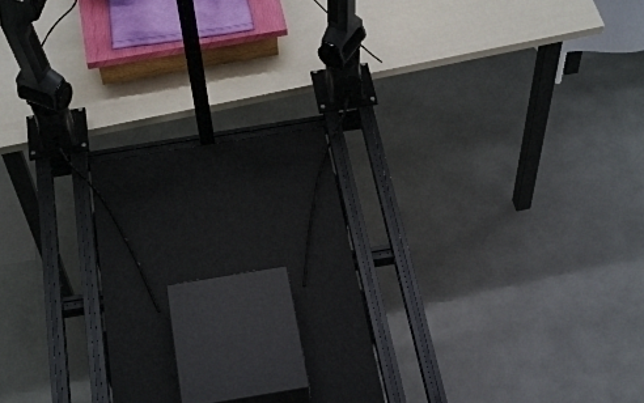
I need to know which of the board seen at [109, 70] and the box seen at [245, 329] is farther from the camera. The board.
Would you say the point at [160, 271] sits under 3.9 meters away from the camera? Yes.
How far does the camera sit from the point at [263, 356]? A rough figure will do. 2.4 meters.
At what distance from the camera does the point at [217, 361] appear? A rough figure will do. 2.4 meters.
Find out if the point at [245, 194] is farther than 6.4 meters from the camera No.
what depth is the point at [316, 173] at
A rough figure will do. 2.7 meters.
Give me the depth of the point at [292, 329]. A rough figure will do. 2.4 meters.
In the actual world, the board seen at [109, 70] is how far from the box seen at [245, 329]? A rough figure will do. 0.7 meters.
